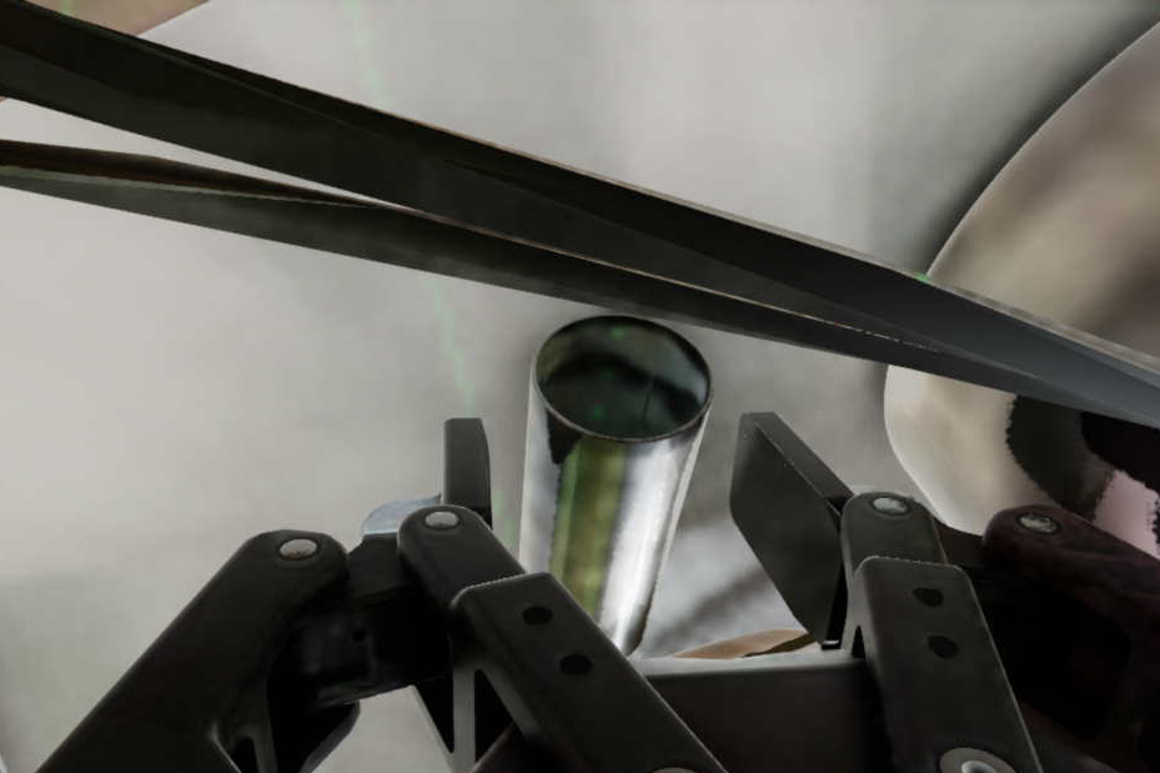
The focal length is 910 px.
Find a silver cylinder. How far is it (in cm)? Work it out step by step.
Location: (608, 382)
Endpoints: (525, 455), (683, 500)
Size in the image = sqrt((683 - 525)^2 + (500 - 455)^2) = 164 px
True size: about 3.1 cm
Depth = focal length * true size / size in the image = 910 * 3.1 / 164 = 17.2 cm
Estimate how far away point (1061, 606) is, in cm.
12.0
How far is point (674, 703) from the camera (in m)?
0.092
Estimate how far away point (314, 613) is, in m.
0.108
